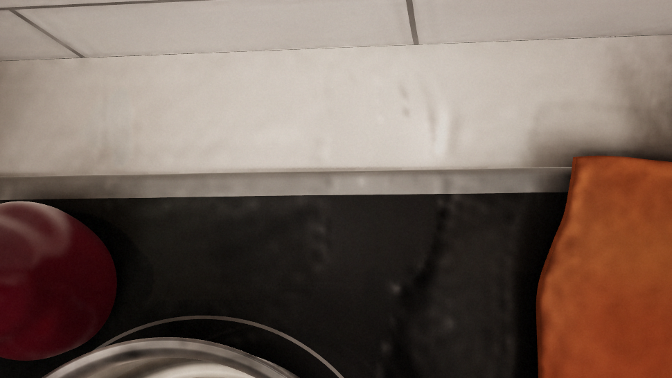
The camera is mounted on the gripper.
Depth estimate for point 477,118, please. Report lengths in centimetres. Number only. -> 18.8
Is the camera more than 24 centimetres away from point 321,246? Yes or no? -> No.
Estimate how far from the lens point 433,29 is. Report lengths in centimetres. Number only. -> 18.3
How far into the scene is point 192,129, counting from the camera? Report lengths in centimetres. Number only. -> 20.1
